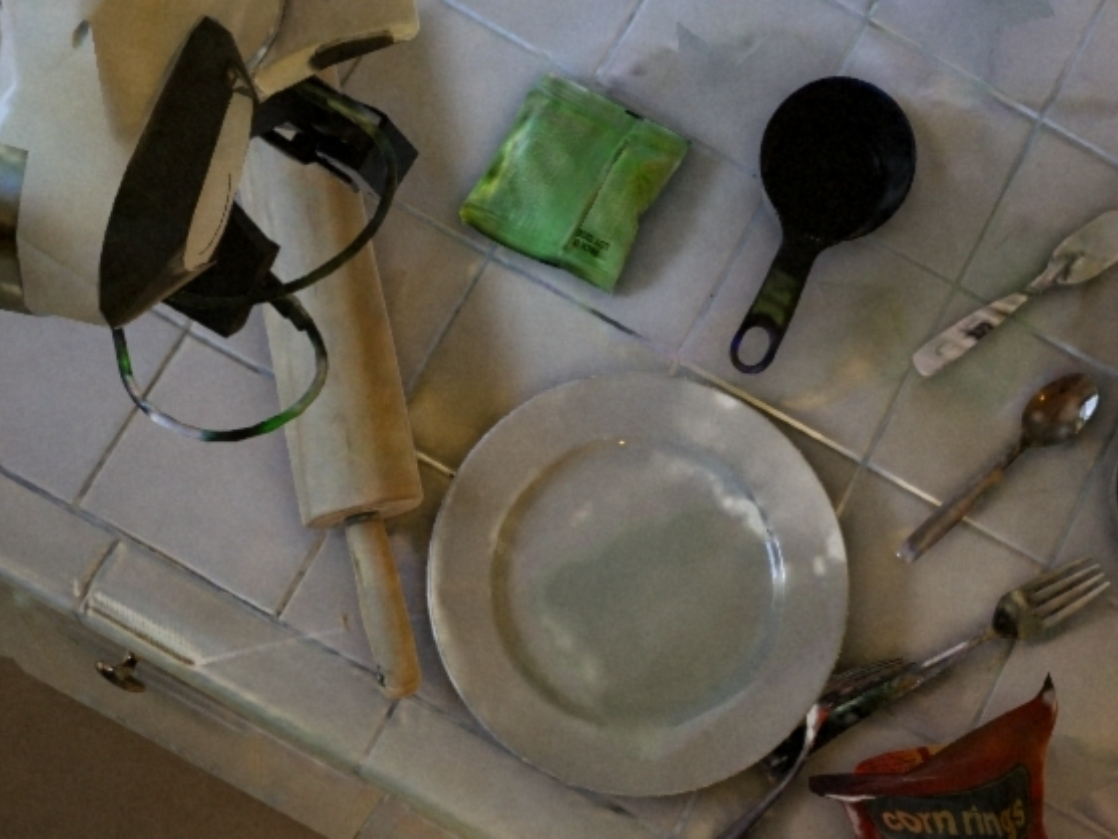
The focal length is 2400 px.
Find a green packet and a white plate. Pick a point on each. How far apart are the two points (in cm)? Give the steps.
Green packet: pixel (599, 177), depth ≈ 124.7 cm
White plate: pixel (659, 567), depth ≈ 121.4 cm
Offset in the image plane ≈ 20.1 cm
Depth offset = 124.7 − 121.4 = 3.3 cm
Distance = √(offset in the image plane² + depth offset²) = √(20.1² + 3.3²) = 20.4 cm
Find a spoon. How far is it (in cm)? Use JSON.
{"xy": [1108, 239], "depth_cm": 132.2}
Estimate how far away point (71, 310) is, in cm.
80.5
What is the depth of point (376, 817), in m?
1.58
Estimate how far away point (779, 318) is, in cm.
123.3
